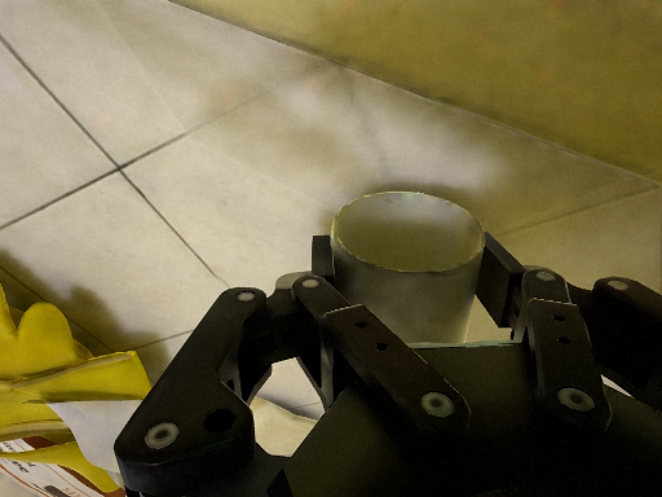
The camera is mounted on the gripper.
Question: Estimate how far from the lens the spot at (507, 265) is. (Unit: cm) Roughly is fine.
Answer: 14 cm

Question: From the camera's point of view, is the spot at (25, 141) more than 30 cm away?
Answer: No

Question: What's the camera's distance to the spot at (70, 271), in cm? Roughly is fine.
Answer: 24 cm

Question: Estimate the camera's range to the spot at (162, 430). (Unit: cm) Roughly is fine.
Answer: 8 cm

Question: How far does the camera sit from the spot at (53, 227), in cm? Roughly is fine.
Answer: 21 cm

